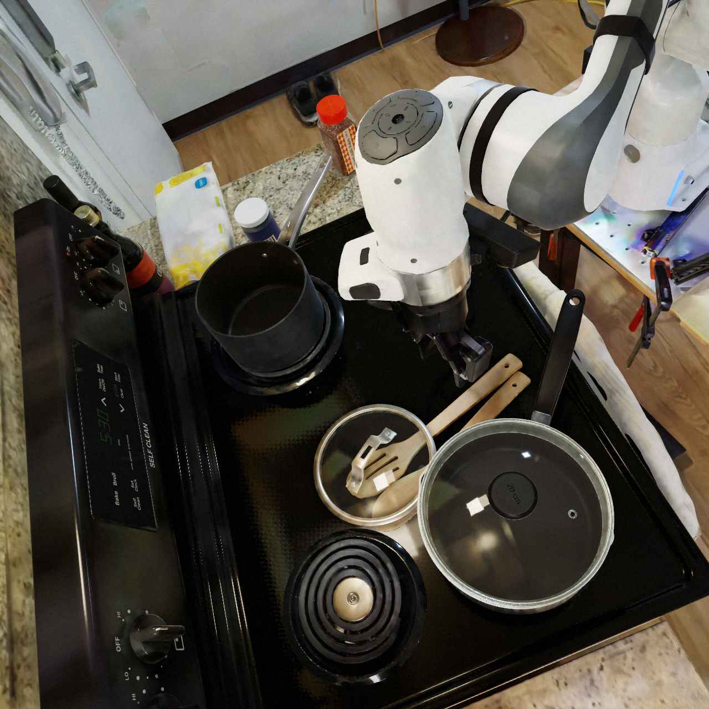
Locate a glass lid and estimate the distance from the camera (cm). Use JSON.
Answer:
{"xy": [391, 458], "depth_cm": 81.6}

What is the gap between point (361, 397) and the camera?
899 millimetres

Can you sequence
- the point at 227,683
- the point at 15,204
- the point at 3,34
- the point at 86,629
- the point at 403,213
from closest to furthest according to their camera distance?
1. the point at 403,213
2. the point at 86,629
3. the point at 227,683
4. the point at 15,204
5. the point at 3,34

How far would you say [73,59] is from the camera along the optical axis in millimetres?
1626

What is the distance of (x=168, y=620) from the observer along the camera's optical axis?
2.023 feet

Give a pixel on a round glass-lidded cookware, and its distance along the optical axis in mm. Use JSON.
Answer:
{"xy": [508, 523], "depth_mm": 641}

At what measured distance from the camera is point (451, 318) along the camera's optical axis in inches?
23.80

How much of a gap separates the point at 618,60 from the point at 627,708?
2.253ft

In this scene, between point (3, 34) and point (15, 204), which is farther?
point (3, 34)

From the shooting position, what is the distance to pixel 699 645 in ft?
4.612

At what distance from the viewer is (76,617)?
531 millimetres

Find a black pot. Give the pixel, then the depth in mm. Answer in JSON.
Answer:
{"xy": [281, 310], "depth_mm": 994}

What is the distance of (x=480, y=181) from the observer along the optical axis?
503mm

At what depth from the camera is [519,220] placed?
4.317ft

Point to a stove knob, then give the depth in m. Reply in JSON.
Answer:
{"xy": [153, 638], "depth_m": 0.549}

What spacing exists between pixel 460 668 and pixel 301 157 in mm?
998

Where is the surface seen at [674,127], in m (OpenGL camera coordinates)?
(0.508, 0.360, -0.944)

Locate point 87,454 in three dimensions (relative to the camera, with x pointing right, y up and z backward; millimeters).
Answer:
(-284, -106, -634)

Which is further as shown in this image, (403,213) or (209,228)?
(209,228)

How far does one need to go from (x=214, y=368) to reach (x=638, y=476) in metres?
0.648

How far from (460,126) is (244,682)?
68.3 centimetres
